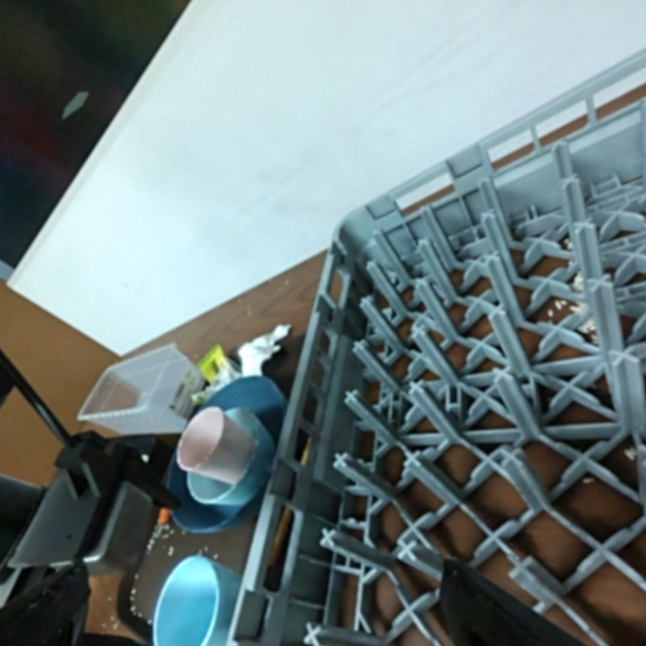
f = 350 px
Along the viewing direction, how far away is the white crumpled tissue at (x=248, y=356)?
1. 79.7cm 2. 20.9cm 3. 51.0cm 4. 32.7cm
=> 3
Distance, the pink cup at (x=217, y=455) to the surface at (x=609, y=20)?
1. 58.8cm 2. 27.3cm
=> 1
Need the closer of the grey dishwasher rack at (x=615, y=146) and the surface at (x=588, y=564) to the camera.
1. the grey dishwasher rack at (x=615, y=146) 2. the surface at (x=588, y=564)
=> 2
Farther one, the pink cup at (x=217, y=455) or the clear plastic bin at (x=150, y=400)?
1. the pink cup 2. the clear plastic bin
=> 2
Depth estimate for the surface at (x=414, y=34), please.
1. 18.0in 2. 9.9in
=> 1
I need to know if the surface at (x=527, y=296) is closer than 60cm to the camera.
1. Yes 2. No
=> 1
